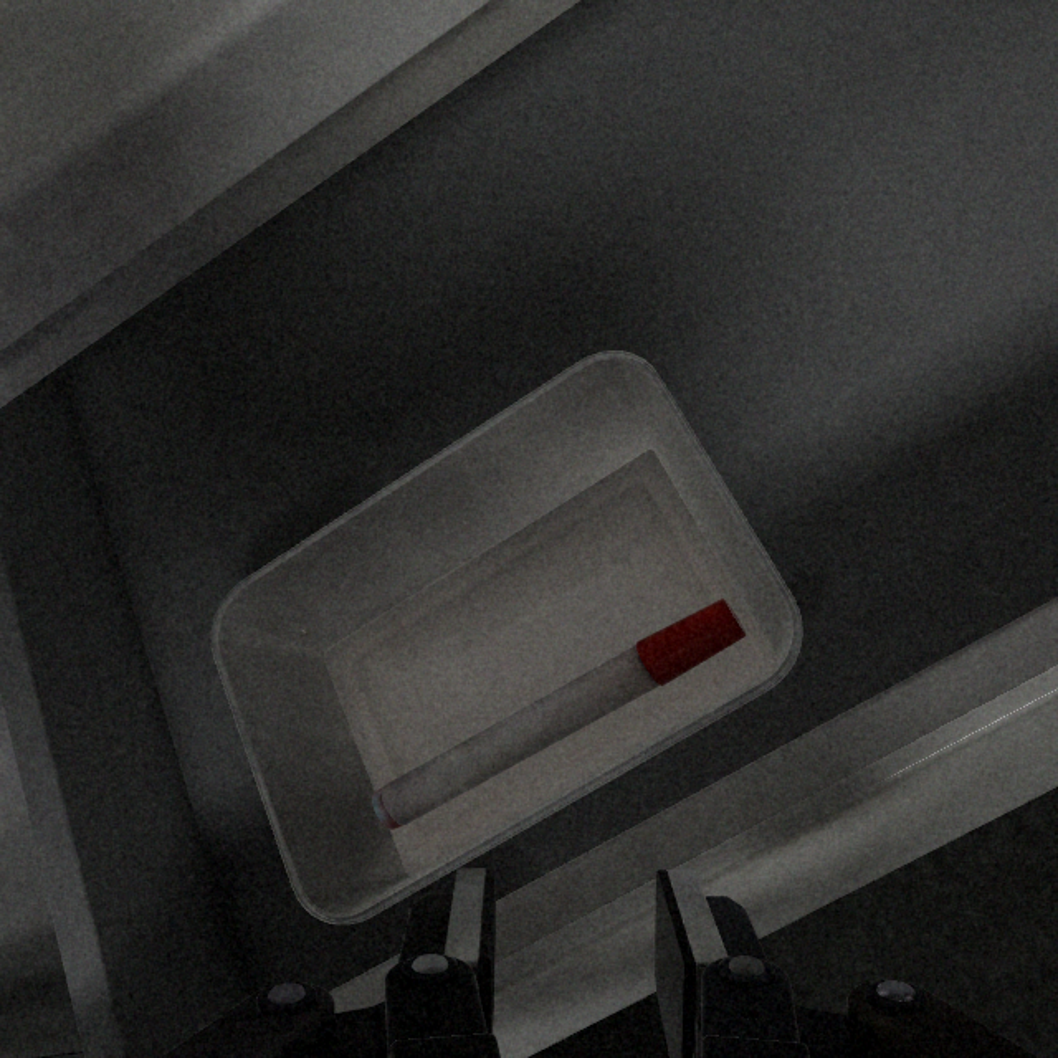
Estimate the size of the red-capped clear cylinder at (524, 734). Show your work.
True span ≈ 13.1 cm
Opposite edges: (378, 817), (736, 615)
Span in the image = sqrt((736 - 378)^2 + (817 - 615)^2) = 411 px
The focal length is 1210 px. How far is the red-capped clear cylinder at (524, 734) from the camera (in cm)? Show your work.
Depth = focal length * true span / span in the image = 1210 * 13.1 / 411 = 38.6 cm
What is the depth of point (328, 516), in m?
0.451
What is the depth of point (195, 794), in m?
0.438
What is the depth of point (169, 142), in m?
0.284
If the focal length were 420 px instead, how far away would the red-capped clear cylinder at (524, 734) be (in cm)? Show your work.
Depth = focal length * true span / span in the image = 420 * 13.1 / 411 = 13.4 cm
